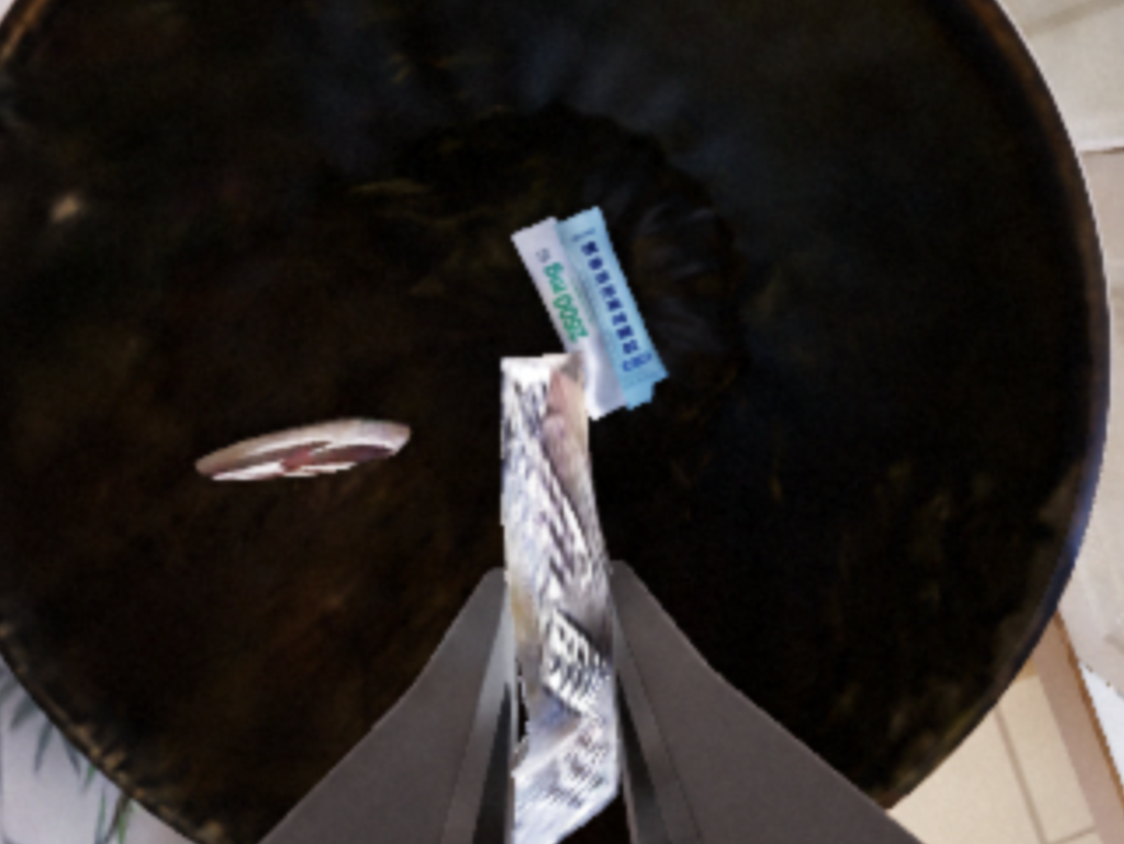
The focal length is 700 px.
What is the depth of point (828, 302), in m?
0.273
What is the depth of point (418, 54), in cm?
25.0
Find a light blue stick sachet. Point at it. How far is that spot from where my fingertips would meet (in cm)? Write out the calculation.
Where the fingertips would meet: at (558, 598), depth ≈ 10.7 cm
Light blue stick sachet: at (621, 309), depth ≈ 34.9 cm
Ahead = object depth - fingertip depth = 34.9 - 10.7 = 24.2 cm
Right of the fingertips ≈ 2.7 cm
Down from the fingertips ≈ -6.1 cm
Total distance = √(ahead² + right² + down²) = √(24.2² + 2.7² + (-6.1)²) = 25.1 cm
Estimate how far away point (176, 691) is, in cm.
19.8
